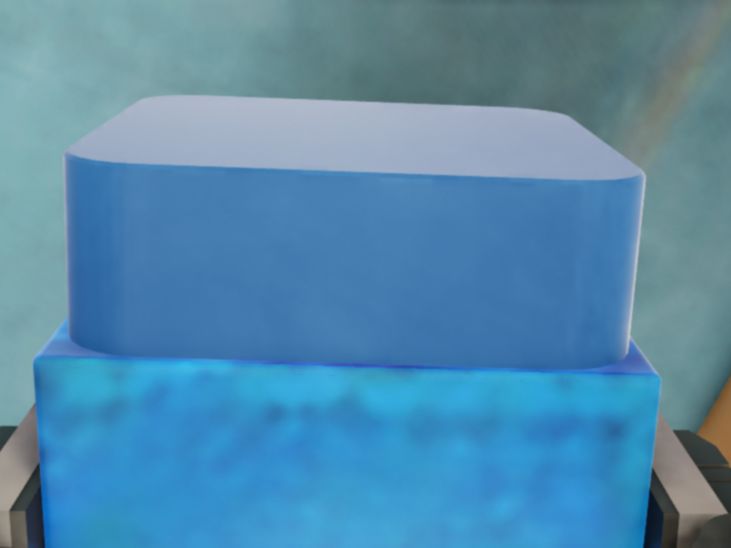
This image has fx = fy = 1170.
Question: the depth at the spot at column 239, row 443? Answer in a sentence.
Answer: The z-distance from the camera to the spot at column 239, row 443 is 12.1 cm.

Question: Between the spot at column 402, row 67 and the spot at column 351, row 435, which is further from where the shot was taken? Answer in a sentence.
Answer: Comparing how far the spot at column 351, row 435 and the spot at column 402, row 67 are from the camera, the farther is the spot at column 402, row 67.

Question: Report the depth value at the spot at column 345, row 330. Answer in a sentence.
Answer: The picture puts the spot at column 345, row 330 at a depth of 11.9 cm.

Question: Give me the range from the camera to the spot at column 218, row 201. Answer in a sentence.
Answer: The camera is separated from the spot at column 218, row 201 by 11.5 cm.

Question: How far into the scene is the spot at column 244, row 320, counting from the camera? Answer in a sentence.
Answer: Relative to the camera, the spot at column 244, row 320 sits at a depth of 11.8 cm.

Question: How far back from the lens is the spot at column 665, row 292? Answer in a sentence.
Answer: The spot at column 665, row 292 has a depth from the camera of 29.1 cm.

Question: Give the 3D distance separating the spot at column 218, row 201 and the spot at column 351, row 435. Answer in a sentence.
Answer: The direct distance between the spot at column 218, row 201 and the spot at column 351, row 435 works out to 2.8 cm.

